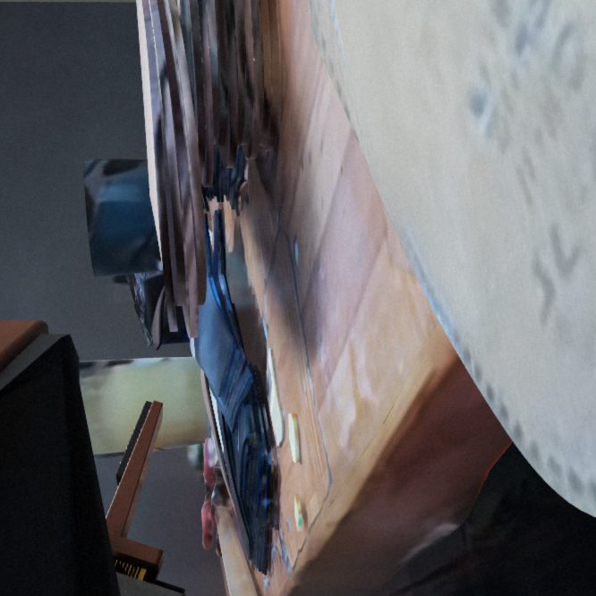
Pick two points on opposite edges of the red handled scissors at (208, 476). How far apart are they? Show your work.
Real size ~ 11.6 cm
Endpoints: (206, 549), (210, 437)
Size in pixels = sqrt((210 - 206)**2 + (549 - 437)**2) = 112 px
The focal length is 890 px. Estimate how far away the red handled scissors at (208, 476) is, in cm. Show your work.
Distance from the camera = focal length * real size / size in pixels = 890 * 11.6 / 112 = 92.2 cm
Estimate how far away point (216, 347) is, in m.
0.609
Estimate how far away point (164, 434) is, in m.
0.968
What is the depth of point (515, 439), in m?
0.184
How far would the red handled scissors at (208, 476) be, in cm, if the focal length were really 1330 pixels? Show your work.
Distance from the camera = focal length * real size / size in pixels = 1330 * 11.6 / 112 = 137.8 cm
